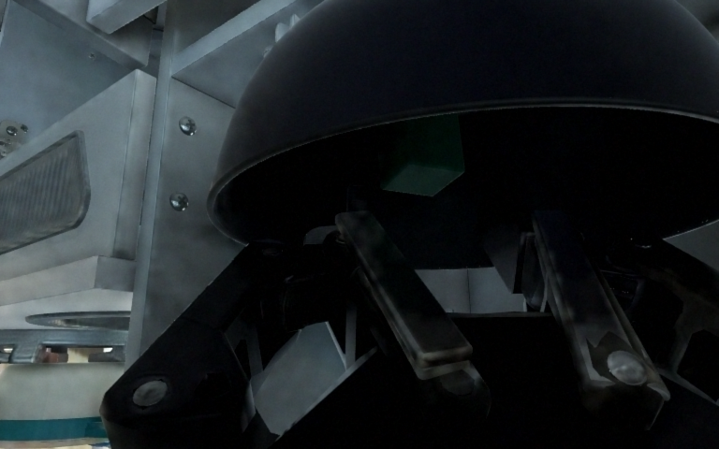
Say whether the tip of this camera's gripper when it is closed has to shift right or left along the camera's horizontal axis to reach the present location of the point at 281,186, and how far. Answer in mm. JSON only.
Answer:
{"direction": "left", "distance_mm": 56}

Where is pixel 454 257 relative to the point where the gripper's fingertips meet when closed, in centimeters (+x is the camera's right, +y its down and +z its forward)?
(2.6, 2.6, 7.2)

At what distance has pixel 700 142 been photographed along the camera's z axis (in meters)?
0.16

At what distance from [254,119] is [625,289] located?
0.332 feet

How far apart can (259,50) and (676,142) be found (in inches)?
5.98

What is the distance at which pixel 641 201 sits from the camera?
7.46 inches

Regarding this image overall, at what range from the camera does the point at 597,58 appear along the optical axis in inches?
3.45

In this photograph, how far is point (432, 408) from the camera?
0.235 ft

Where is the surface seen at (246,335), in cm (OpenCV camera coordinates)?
(-2.4, 2.4, 10.2)

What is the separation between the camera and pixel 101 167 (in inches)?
7.50

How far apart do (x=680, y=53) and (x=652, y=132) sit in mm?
95

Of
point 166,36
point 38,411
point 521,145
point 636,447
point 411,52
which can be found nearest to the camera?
point 636,447

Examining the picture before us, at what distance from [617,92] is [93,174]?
0.19 meters

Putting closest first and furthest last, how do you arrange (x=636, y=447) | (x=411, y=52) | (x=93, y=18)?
(x=636, y=447) → (x=411, y=52) → (x=93, y=18)

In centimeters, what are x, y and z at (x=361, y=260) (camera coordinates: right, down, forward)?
(0.0, 0.8, 10.1)

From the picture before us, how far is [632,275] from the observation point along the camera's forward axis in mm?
119

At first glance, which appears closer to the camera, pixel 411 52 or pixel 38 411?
pixel 411 52

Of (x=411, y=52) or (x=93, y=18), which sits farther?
(x=93, y=18)

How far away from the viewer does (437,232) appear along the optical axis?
24.5cm

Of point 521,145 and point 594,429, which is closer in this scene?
point 594,429

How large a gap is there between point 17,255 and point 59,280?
6.7 centimetres

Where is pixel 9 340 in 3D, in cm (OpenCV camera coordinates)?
(-27.2, 9.0, 37.2)

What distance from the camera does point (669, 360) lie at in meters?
0.11

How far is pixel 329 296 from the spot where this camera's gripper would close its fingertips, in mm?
64

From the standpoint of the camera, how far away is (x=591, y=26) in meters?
0.09

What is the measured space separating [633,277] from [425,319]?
6.9cm

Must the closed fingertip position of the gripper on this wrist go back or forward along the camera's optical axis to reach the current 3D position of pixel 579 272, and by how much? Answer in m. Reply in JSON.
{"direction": "back", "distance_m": 0.074}
